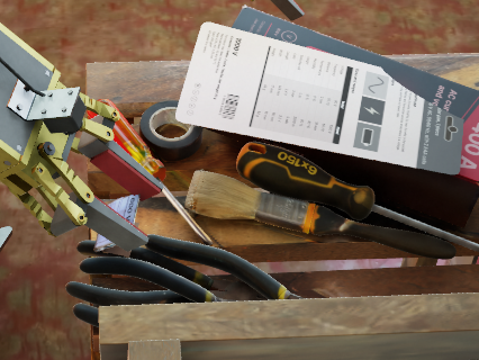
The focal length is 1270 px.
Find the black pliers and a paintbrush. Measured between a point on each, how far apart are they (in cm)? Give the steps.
Black pliers: at (243, 270), depth ≈ 100.9 cm
Paintbrush: at (261, 207), depth ≈ 106.6 cm
Offset in the image plane ≈ 5.2 cm
Depth offset = 106.6 - 100.9 = 5.7 cm
Distance = √(offset in the image plane² + depth offset²) = √(5.2² + 5.7²) = 7.7 cm
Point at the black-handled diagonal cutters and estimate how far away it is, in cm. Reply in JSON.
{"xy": [146, 269], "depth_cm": 98.1}
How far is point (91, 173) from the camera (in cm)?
110.5
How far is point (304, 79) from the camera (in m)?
1.08
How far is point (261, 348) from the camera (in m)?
0.72
